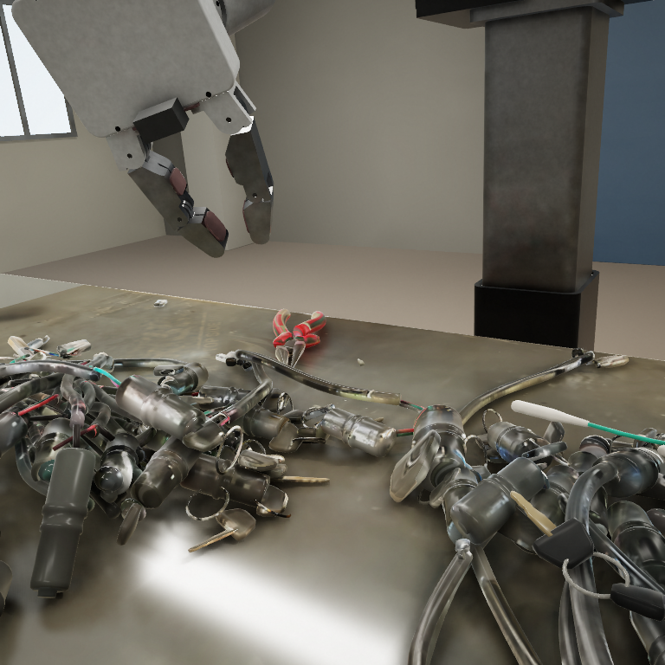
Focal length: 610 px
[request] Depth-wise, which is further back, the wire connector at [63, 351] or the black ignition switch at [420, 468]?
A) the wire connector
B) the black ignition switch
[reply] A) the wire connector
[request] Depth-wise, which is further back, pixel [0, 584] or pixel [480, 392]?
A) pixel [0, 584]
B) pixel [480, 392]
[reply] B) pixel [480, 392]
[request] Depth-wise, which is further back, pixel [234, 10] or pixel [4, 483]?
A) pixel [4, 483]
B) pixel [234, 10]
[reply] B) pixel [234, 10]
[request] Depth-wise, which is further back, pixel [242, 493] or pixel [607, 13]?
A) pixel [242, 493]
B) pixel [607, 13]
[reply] B) pixel [607, 13]
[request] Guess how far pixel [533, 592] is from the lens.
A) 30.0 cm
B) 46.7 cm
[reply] A) 30.0 cm
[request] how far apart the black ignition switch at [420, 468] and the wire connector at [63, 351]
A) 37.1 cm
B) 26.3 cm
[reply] A) 37.1 cm
